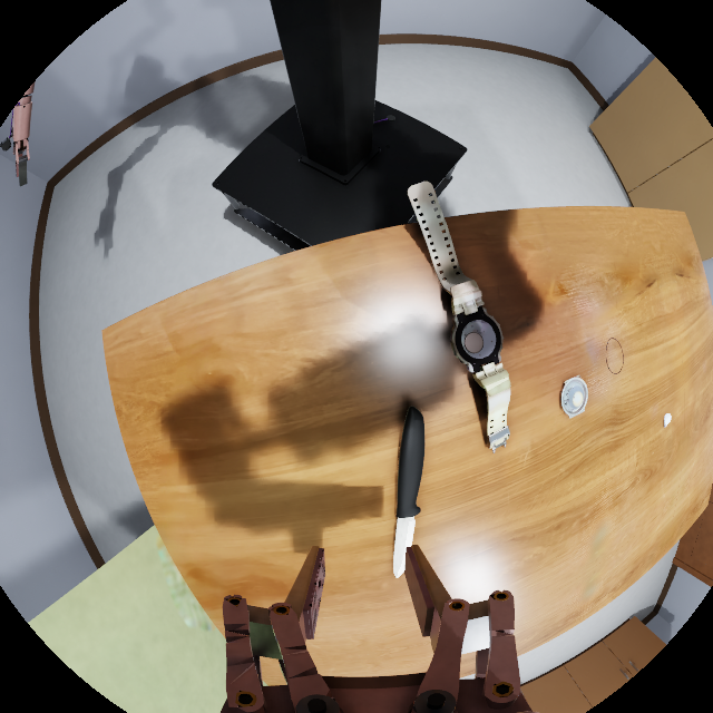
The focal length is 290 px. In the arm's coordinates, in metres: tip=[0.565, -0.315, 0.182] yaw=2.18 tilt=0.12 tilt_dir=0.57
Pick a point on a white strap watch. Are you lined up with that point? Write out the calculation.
White strap watch: at (487, 338)
Where the gripper would land: (362, 479)
Gap right in the picture: about 0.116 m
Gap up in the picture: about 0.135 m
Picture right, in the arm's axes = (cos(yaw), sin(yaw)) = (cos(2.18), sin(2.18)) = (-0.572, 0.820)
Picture up, in the arm's axes = (-sin(yaw), cos(yaw)) = (-0.820, -0.572)
Move = gap right * picture right + gap up * picture up = 0.116 * (-0.572, 0.820) + 0.135 * (-0.820, -0.572) = (-0.177, 0.018) m
Target = tip + move = (0.565, -0.315) + (-0.177, 0.018) = (0.388, -0.297) m
Length of the move = sqrt((-0.177)^2 + 0.018^2) = 0.178 m
Lined up (within 0.02 m)? 0.178 >= 0.02, so no
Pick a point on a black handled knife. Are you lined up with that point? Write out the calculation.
Black handled knife: at (414, 462)
Where the gripper would land: (362, 479)
Gap right in the picture: about 0.048 m
Gap up in the picture: about 0.020 m
Picture right, in the arm's axes = (cos(yaw), sin(yaw)) = (cos(2.18), sin(2.18)) = (-0.572, 0.820)
Picture up, in the arm's axes = (-sin(yaw), cos(yaw)) = (-0.820, -0.572)
Move = gap right * picture right + gap up * picture up = 0.048 * (-0.572, 0.820) + 0.020 * (-0.820, -0.572) = (-0.044, 0.028) m
Target = tip + move = (0.565, -0.315) + (-0.044, 0.028) = (0.521, -0.287) m
Length of the move = sqrt((-0.044)^2 + 0.028^2) = 0.052 m
Lined up (within 0.02 m)? 0.052 >= 0.02, so no
